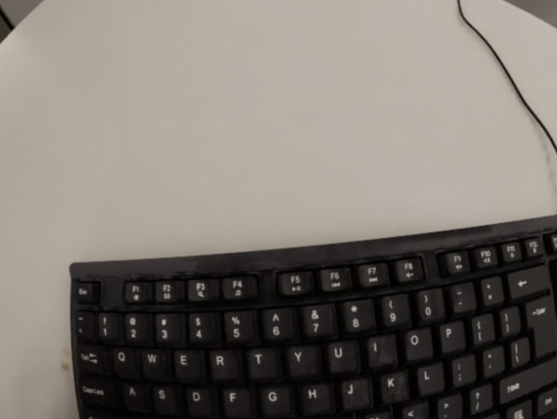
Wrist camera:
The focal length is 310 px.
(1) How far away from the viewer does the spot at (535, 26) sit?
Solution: 25.9 cm
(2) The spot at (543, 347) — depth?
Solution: 11.9 cm
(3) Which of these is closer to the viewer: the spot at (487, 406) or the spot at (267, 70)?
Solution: the spot at (487, 406)
